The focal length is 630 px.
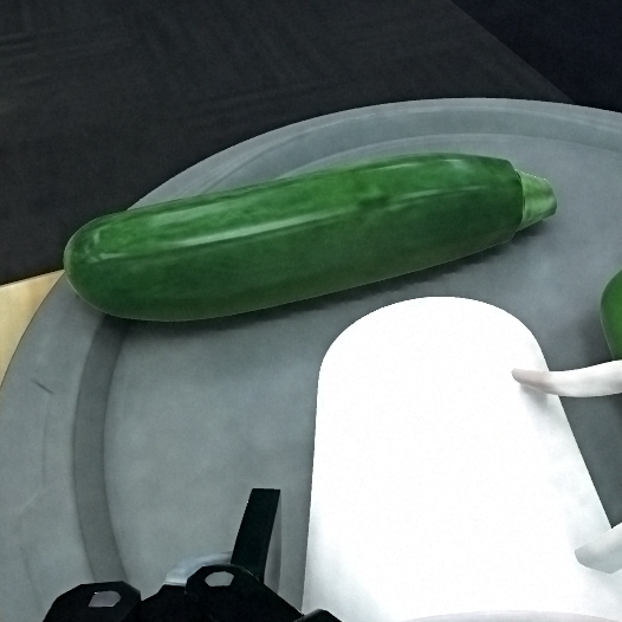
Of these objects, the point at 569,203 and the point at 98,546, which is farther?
the point at 569,203

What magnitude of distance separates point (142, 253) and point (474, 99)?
7.80 inches

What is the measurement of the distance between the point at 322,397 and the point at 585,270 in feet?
0.477

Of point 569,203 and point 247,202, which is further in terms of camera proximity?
point 569,203

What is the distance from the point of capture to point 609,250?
0.260m

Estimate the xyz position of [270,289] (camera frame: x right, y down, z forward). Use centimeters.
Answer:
(-1.4, -0.8, 22.3)

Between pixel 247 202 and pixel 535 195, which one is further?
pixel 535 195

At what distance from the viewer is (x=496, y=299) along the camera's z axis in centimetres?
24.3

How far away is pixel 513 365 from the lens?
0.474 ft

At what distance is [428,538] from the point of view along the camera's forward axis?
0.111m

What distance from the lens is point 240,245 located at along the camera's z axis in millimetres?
215

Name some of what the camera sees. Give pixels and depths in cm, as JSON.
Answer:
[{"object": "big green cucumber", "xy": [130, 274], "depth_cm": 21.1}, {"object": "white cup", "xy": [458, 509], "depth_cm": 11.4}]

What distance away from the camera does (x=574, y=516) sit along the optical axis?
0.383 feet

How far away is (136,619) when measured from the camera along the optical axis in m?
0.100

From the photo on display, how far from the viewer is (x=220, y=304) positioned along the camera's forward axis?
0.732 ft

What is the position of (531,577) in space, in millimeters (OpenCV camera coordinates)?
(37, 45, 103)

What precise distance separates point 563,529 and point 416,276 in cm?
15.1
